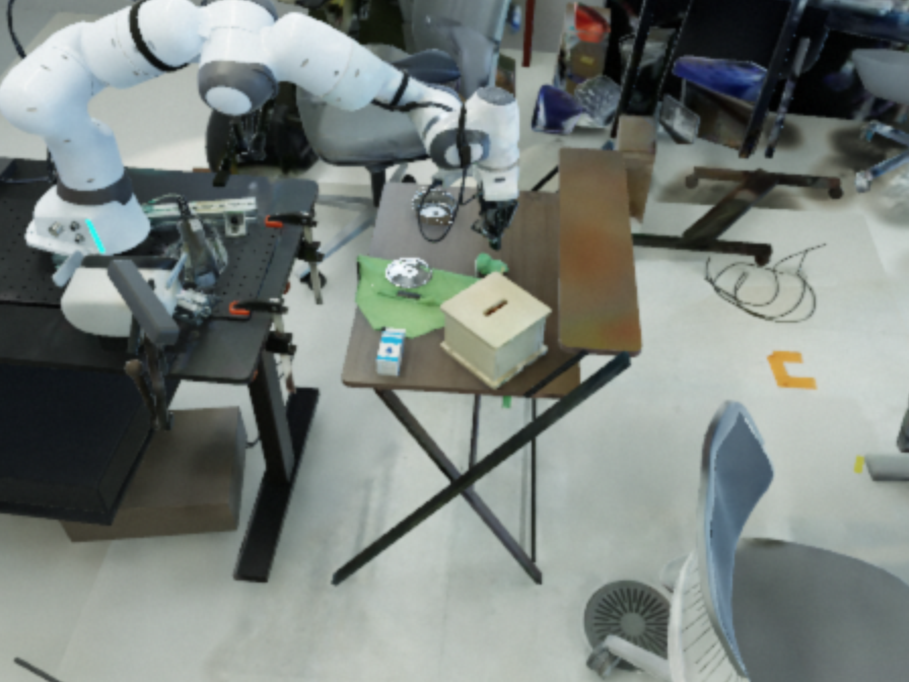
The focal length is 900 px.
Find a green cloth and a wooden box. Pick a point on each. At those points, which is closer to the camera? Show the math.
Green cloth: at (408, 305), depth ≈ 181.3 cm
Wooden box: at (467, 327), depth ≈ 162.6 cm
Comparison: 162.6 < 181.3
Closer to the camera: wooden box
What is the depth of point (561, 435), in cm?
249.8
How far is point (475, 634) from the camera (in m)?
2.076
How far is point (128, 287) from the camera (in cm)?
128.4
